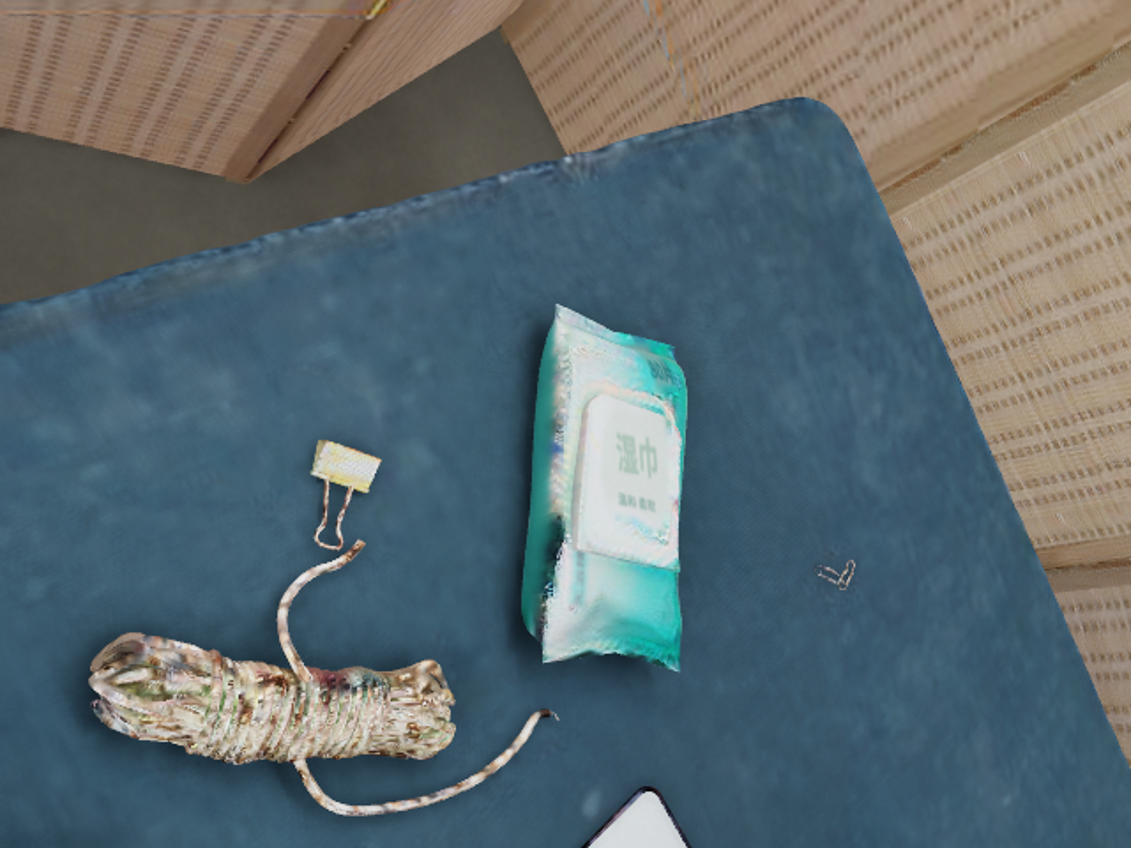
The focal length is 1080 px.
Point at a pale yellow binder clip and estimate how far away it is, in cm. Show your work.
Location: (327, 453)
Edge pixels: (316, 542), (350, 449)
Span in the image = √((350 − 316)² + (542 − 449)²) = 99 px
Physical span ≈ 5.1 cm
Depth = focal length × physical span ÷ span in the image = 1080 × 5.1 ÷ 99 = 55.6 cm
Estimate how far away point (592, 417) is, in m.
0.61
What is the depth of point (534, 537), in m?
0.61
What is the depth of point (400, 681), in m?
0.53
